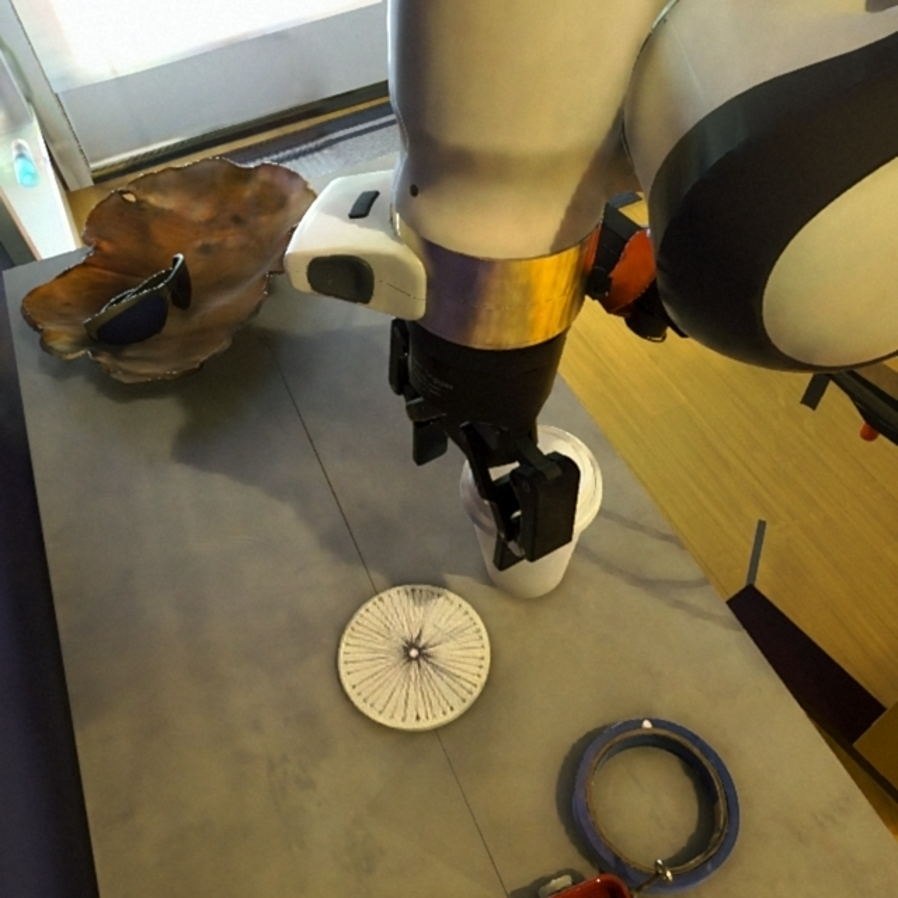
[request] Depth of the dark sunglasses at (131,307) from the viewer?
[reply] Maybe 0.709 m.
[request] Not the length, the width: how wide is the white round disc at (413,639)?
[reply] I'd estimate 0.103 m.
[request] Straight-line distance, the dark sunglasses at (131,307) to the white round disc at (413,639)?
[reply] roughly 0.383 m
